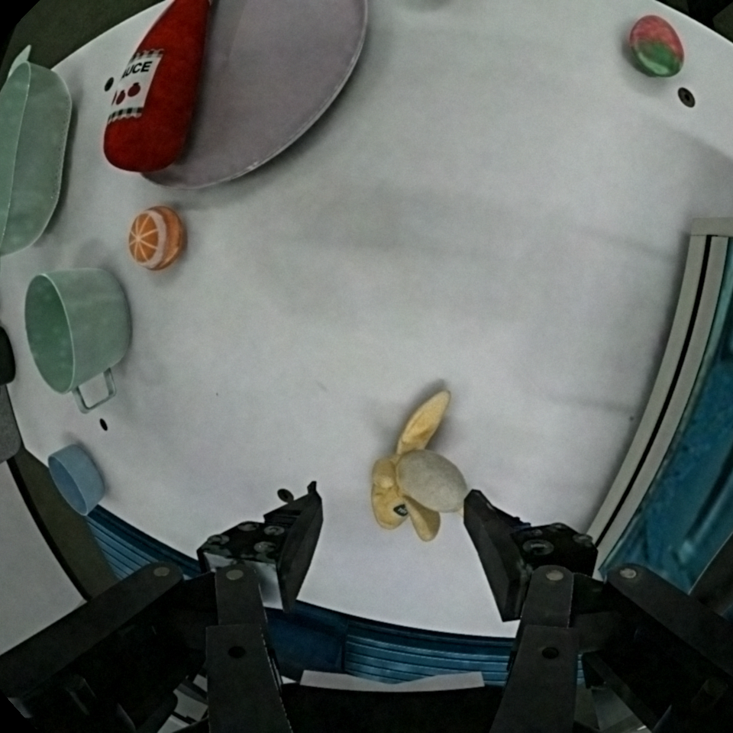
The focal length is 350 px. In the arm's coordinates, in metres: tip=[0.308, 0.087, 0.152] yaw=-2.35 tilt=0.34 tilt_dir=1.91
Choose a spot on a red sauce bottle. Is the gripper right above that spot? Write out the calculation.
Red sauce bottle: at (150, 115)
Spot straight below the gripper: (422, 390)
Error right in the picture ≈ -0.198 m
Error up in the picture ≈ 0.232 m
Picture right, in the arm's axes = (cos(yaw), sin(yaw)) = (cos(-2.35), sin(-2.35)) = (-0.703, -0.711)
Picture up, in the arm's axes = (-sin(yaw), cos(yaw)) = (0.711, -0.703)
Move = error right × picture right + error up × picture up = -0.198 × (-0.703, -0.711) + 0.232 × (0.711, -0.703) = (0.304, -0.022) m
New position = tip + move = (0.308, 0.087) + (0.304, -0.022) = (0.612, 0.065) m
Distance to move = √(0.304² + (-0.022)²) = 0.305 m
Lined up (within 0.02 m)? 0.305 ≥ 0.02, so no
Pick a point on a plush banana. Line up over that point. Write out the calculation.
Plush banana: at (397, 494)
Spot straight below the gripper: (422, 390)
Error right in the picture ≈ -0.013 m
Error up in the picture ≈ -0.069 m
Picture right, in the arm's axes = (cos(yaw), sin(yaw)) = (cos(-2.35), sin(-2.35)) = (-0.703, -0.711)
Picture up, in the arm's axes = (-sin(yaw), cos(yaw)) = (0.711, -0.703)
Move = error right × picture right + error up × picture up = -0.013 × (-0.703, -0.711) + (-0.069) × (0.711, -0.703) = (-0.040, 0.058) m
New position = tip + move = (0.308, 0.087) + (-0.040, 0.058) = (0.268, 0.145) m
Distance to move = √((-0.040)² + 0.058²) = 0.070 m
Already lined up (within 0.02 m)? 0.070 ≥ 0.02, so no
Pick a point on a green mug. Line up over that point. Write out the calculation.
Green mug: at (79, 320)
Spot straight below the gripper: (422, 390)
Error right in the picture ≈ -0.304 m
Error up in the picture ≈ 0.075 m
Picture right, in the arm's axes = (cos(yaw), sin(yaw)) = (cos(-2.35), sin(-2.35)) = (-0.703, -0.711)
Picture up, in the arm's axes = (-sin(yaw), cos(yaw)) = (0.711, -0.703)
Move = error right × picture right + error up × picture up = -0.304 × (-0.703, -0.711) + 0.075 × (0.711, -0.703) = (0.267, 0.163) m
New position = tip + move = (0.308, 0.087) + (0.267, 0.163) = (0.575, 0.250) m
Distance to move = √(0.267² + 0.163²) = 0.313 m
Already lined up (within 0.02 m)? 0.313 ≥ 0.02, so no
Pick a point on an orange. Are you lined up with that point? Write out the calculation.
Orange: at (147, 249)
Spot straight below the gripper: (422, 390)
Error right in the picture ≈ -0.228 m
Error up in the picture ≈ 0.126 m
Picture right, in the arm's axes = (cos(yaw), sin(yaw)) = (cos(-2.35), sin(-2.35)) = (-0.703, -0.711)
Picture up, in the arm's axes = (-sin(yaw), cos(yaw)) = (0.711, -0.703)
Move = error right × picture right + error up × picture up = -0.228 × (-0.703, -0.711) + 0.126 × (0.711, -0.703) = (0.250, 0.074) m
New position = tip + move = (0.308, 0.087) + (0.250, 0.074) = (0.558, 0.161) m
Distance to move = √(0.250² + 0.074²) = 0.261 m
Lined up (within 0.02 m)? 0.261 ≥ 0.02, so no
